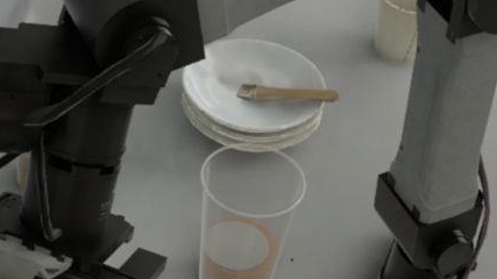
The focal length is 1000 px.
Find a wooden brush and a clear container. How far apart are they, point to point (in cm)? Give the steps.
Wooden brush: at (268, 92), depth ≈ 110.5 cm
Clear container: at (246, 188), depth ≈ 93.7 cm
Offset across the image ≈ 11.4 cm
Depth offset = 110.5 - 93.7 = 16.8 cm
Distance = √(offset across the image² + depth offset²) = √(11.4² + 16.8²) = 20.3 cm
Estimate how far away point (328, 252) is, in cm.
100.6
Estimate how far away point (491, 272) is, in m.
1.009
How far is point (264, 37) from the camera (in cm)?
125.5
